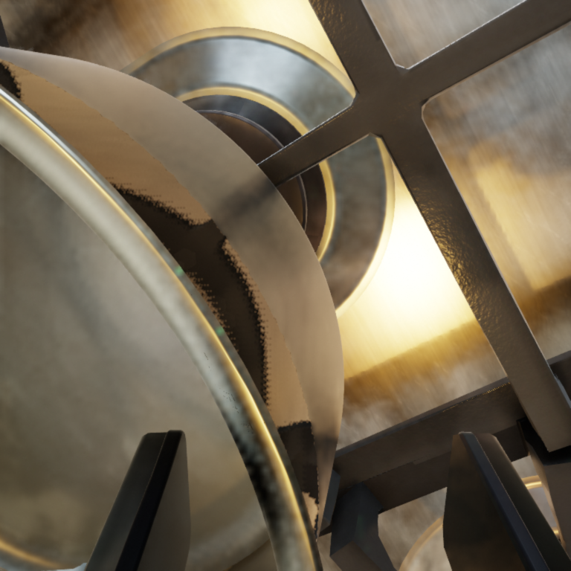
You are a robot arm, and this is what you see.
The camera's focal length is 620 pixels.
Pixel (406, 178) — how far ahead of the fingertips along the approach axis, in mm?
Around 74 mm to go.

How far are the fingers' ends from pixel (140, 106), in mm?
74 mm in a straight line.

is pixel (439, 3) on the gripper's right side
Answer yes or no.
yes

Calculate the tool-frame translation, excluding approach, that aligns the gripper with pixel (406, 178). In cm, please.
To line the gripper up with pixel (406, 178) in its own frame, it should move 2.6 cm to the right and 3.9 cm up.

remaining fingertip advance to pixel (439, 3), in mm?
About 149 mm along the axis.

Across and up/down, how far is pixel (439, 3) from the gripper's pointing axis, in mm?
It's 49 mm to the right and 90 mm up.

